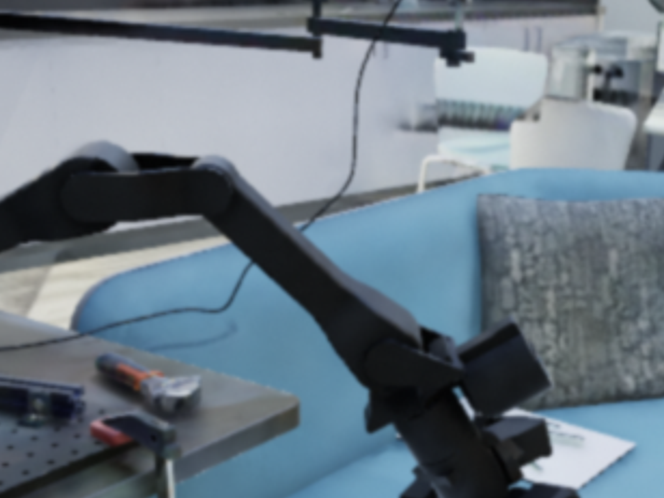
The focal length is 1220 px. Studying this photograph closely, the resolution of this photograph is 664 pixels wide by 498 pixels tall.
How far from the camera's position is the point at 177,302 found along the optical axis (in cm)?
150.2

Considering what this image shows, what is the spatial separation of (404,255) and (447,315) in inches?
5.80

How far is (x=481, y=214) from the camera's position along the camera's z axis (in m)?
1.97

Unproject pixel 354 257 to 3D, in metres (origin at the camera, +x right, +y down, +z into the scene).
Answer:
(0.033, 0.013, 1.755)

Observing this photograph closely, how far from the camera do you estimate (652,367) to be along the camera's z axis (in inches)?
77.78

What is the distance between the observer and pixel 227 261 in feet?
5.24

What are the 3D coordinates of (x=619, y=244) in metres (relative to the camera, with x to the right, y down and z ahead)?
(0.473, -0.008, 1.992)

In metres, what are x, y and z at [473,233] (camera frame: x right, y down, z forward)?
(0.229, -0.024, 1.978)

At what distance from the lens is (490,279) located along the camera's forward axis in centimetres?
194.3

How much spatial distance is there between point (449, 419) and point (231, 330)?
627mm

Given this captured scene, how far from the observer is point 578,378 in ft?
6.37

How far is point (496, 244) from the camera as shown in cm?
194.3

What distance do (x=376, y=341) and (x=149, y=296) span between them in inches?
23.59

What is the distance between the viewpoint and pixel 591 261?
6.454 feet

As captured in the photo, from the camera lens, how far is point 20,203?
92.2 centimetres
